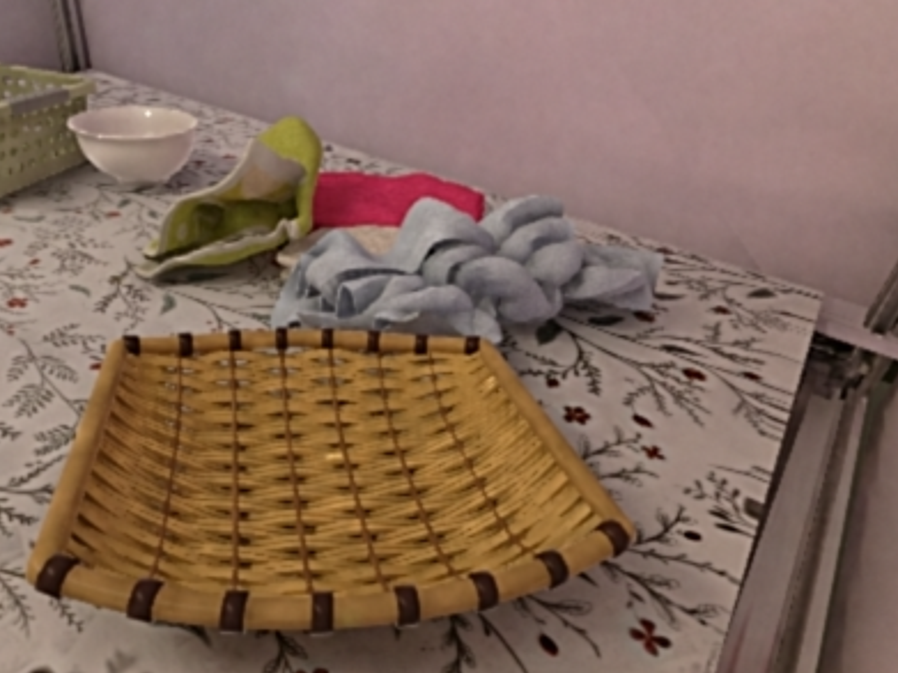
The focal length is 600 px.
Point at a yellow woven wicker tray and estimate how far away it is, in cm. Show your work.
Location: (95, 545)
Edge pixels: (62, 474), (603, 488)
Size in pixels = √((603 − 62)² + (488 − 474)²) = 541 px
Real size ≈ 20.2 cm
Depth = focal length × real size / size in pixels = 600 × 20.2 / 541 = 22.4 cm
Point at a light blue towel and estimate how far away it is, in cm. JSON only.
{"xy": [508, 265], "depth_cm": 37.3}
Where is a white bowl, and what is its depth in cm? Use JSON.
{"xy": [145, 143], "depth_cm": 55.0}
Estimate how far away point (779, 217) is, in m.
0.53
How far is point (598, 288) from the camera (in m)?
0.41
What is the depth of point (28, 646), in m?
0.22
